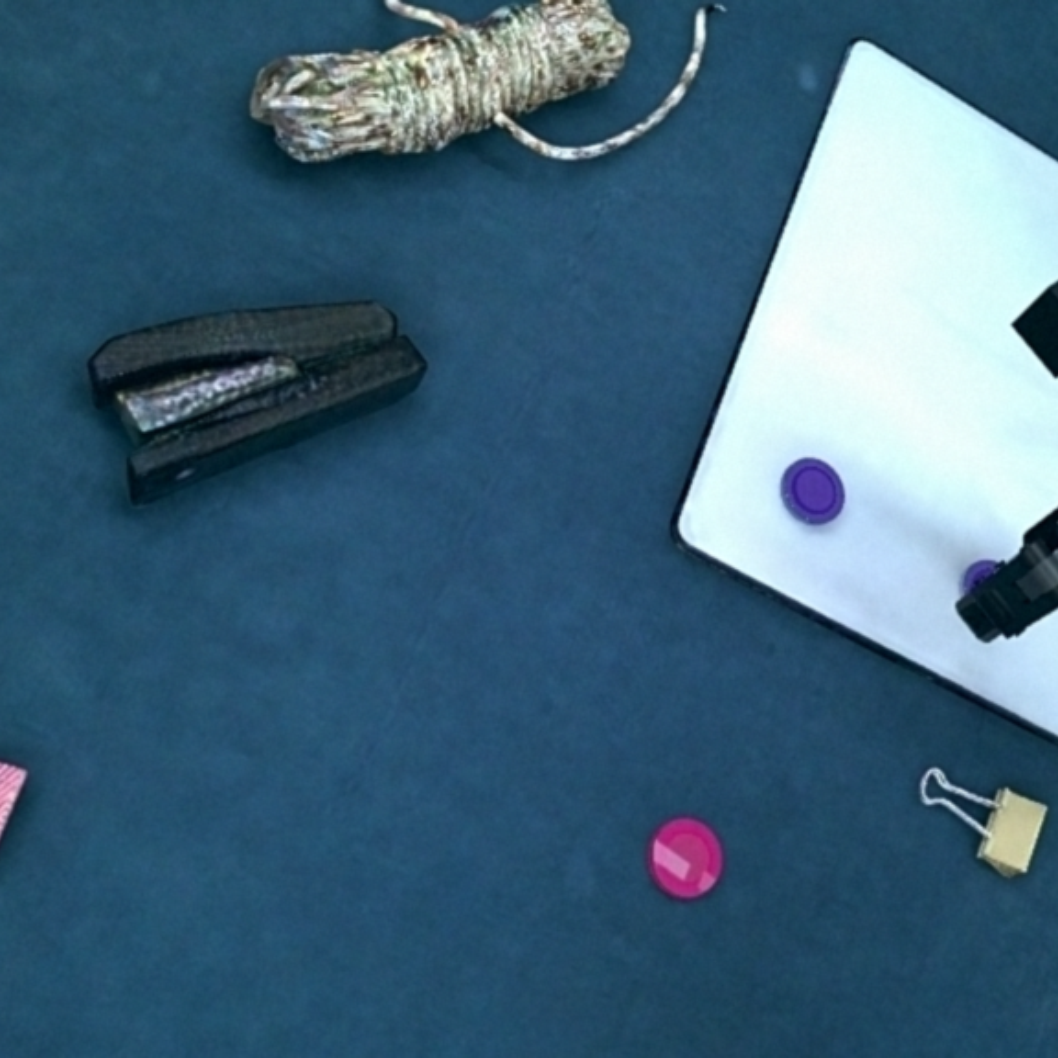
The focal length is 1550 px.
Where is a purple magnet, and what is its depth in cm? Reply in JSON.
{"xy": [823, 487], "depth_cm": 68.6}
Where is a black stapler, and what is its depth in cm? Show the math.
Position in the image: (289, 379)
Opposite edges: (123, 424), (393, 314)
Span in pixels = sqrt((393 - 123)^2 + (424 - 314)^2) = 292 px
Physical span: about 11.1 cm
Distance = focal length * physical span / span in pixels = 1550 * 11.1 / 292 = 58.9 cm
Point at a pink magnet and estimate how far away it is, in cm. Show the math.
Position in the image: (684, 869)
Opposite edges: (685, 819), (685, 898)
Span in pixels = 898 - 819 = 79 px
Physical span: about 3.1 cm
Distance = focal length * physical span / span in pixels = 1550 * 3.1 / 79 = 60.8 cm
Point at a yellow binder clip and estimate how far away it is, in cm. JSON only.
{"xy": [1009, 820], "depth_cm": 67.7}
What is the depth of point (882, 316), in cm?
73.6
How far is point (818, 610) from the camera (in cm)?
67.5
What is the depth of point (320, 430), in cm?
60.5
